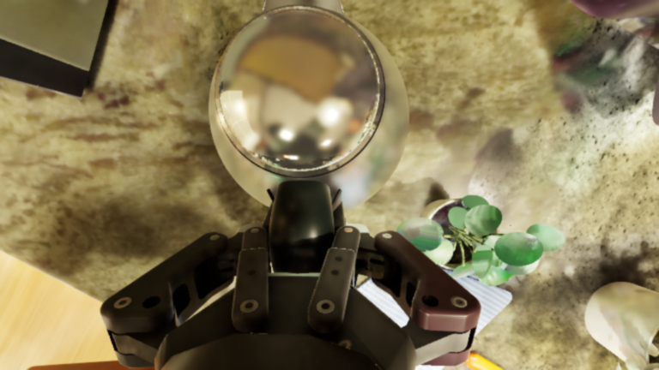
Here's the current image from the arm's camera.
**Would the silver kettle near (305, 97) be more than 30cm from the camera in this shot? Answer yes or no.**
no

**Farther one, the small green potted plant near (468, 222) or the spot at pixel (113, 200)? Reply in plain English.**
The more distant is the spot at pixel (113, 200).

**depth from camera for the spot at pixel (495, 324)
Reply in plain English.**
Around 42.7cm.

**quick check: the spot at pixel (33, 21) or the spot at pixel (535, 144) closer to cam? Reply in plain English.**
The spot at pixel (33, 21) is closer.

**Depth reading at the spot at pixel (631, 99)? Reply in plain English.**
Somewhere near 40.5cm.

